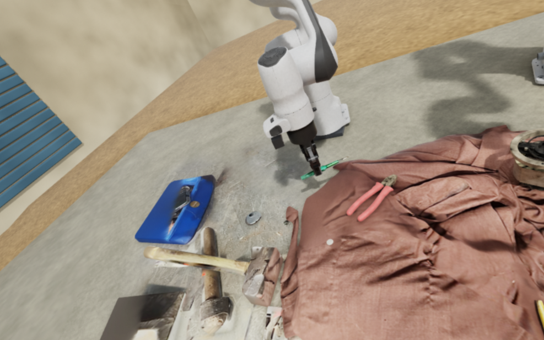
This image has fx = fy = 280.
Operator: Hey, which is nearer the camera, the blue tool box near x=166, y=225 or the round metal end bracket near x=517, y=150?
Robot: Should be the round metal end bracket.
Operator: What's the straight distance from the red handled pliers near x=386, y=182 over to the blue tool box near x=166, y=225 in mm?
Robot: ~804 mm
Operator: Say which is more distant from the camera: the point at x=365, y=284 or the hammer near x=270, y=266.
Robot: The hammer near x=270, y=266 sits farther back.
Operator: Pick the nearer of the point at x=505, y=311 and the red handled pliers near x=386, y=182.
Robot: That would be the point at x=505, y=311.
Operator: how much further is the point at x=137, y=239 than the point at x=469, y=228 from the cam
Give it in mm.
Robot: Close to 560 mm.
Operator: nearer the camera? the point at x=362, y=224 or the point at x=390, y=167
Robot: The point at x=362, y=224, by the look of it.
